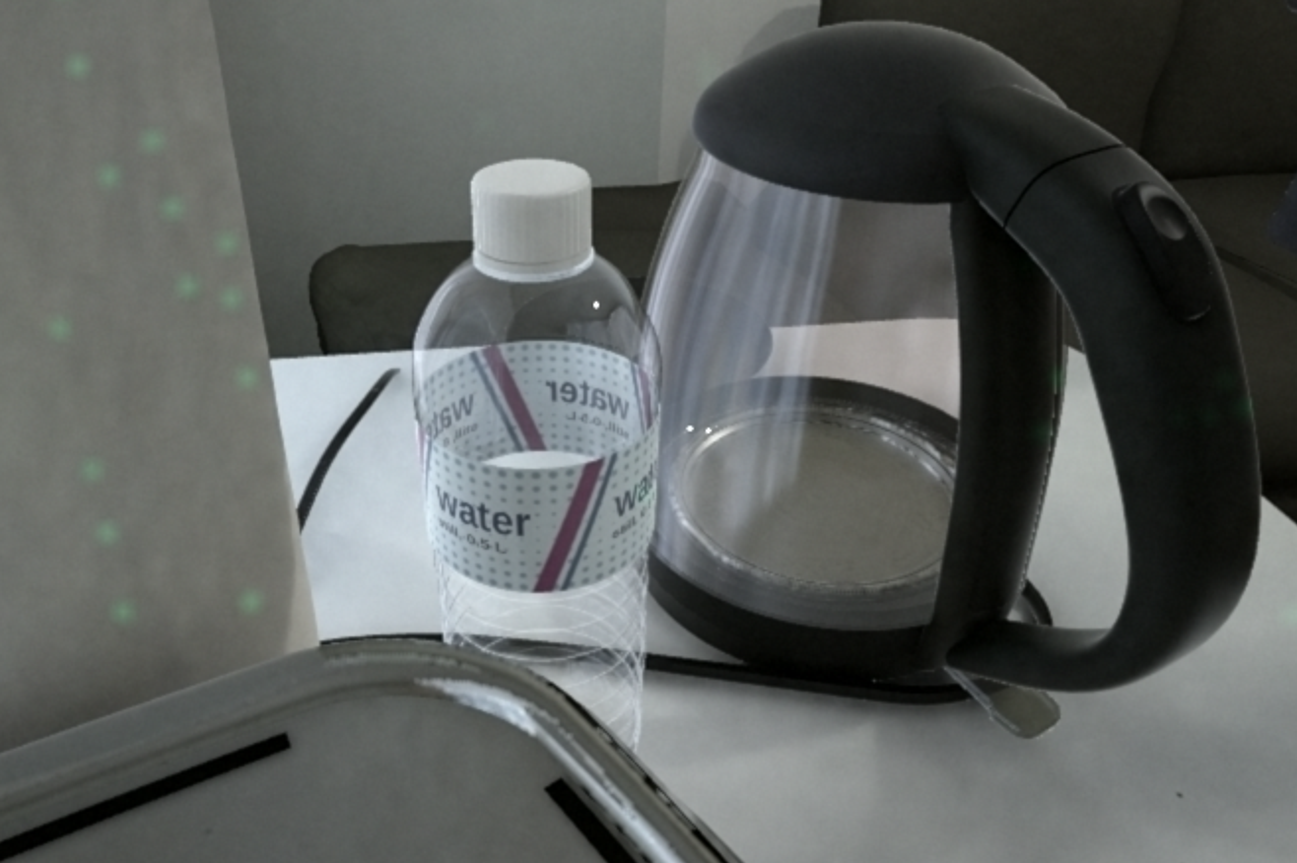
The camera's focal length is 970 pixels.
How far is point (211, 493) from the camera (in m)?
0.135
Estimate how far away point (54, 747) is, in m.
0.103
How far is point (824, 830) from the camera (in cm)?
29.6
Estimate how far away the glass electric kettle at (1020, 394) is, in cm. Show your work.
True size ~ 17.5 cm
Edge pixels: (642, 291), (1259, 459)
Size in the image = sqrt((1259 - 642)**2 + (459 - 291)**2) = 639 px
Depth = focal length * true size / size in the image = 970 * 17.5 / 639 = 26.6 cm
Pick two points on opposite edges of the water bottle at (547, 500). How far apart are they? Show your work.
True size ~ 6.0 cm
Edge pixels: (424, 500), (656, 500)
Size in the image = 656 - 424 = 232 px
